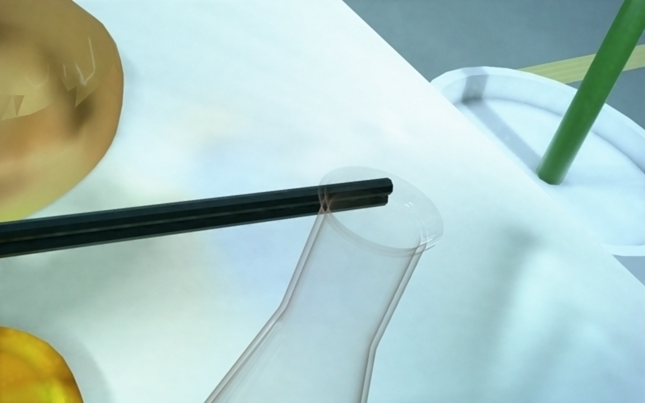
Next: the conical flask at (365, 288) or the surface at (148, 229), which is closer to the camera? the conical flask at (365, 288)
If I'm looking through this camera, how far away is the surface at (641, 234)? Say it as you would aloud. one thousand three hundred eighty-four millimetres
Which sits closer to the camera, the surface at (443, 157) or the surface at (589, 160), in this frame? the surface at (443, 157)
what's the real distance the surface at (589, 160) to the surface at (641, 234)
Say it as you would aloud. one hundred twenty-four millimetres
Work out which of the surface at (567, 126) and the surface at (222, 249) is closer to the camera. the surface at (222, 249)
At what distance from the camera does the surface at (85, 6) appear? Say it as you would aloud. six hundred thirty-one millimetres
Length of the straight line joining the conical flask at (365, 288) and the surface at (567, 126)? Say it as you would aloud. one thousand eighty-four millimetres
Tell me how far it is between the surface at (443, 157) and the surface at (222, 249). Say it as you would aloud. one hundred fifty millimetres
